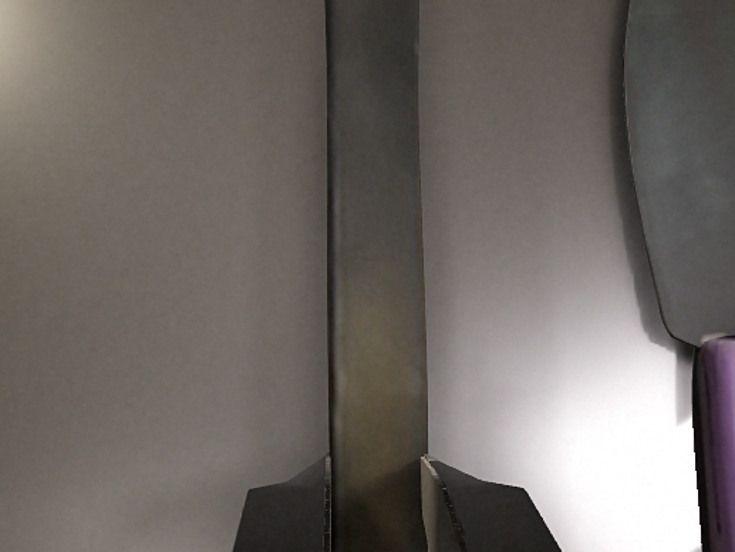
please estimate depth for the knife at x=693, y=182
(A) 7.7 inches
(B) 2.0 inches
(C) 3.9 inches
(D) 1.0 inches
A
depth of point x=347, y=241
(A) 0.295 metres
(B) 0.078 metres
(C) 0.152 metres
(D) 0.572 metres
C
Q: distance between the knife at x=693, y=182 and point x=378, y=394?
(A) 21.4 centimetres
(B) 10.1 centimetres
B
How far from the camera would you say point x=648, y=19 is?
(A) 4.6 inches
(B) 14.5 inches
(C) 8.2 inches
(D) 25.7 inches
C
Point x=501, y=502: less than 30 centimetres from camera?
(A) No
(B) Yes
B
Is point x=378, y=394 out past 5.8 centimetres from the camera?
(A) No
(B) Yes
B
